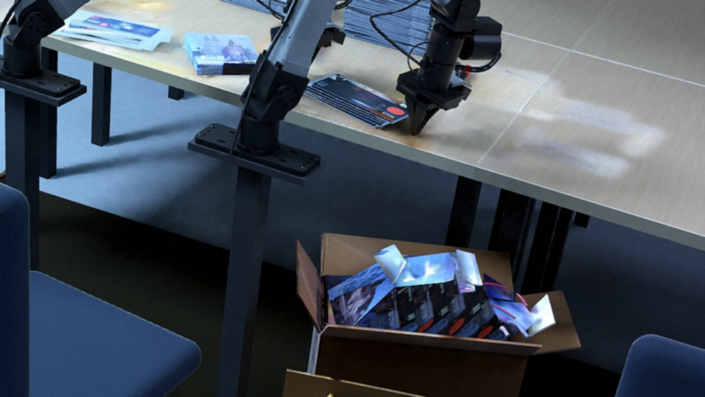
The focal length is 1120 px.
The camera depth at the spot at pixel column 409, row 242 is 2.1 meters.
The real-world distance between the spot at pixel column 236, row 262 and the spot at pixel column 7, row 196 is approximately 0.7 meters.
The depth of the spot at pixel column 488, row 380 is 1.9 meters.
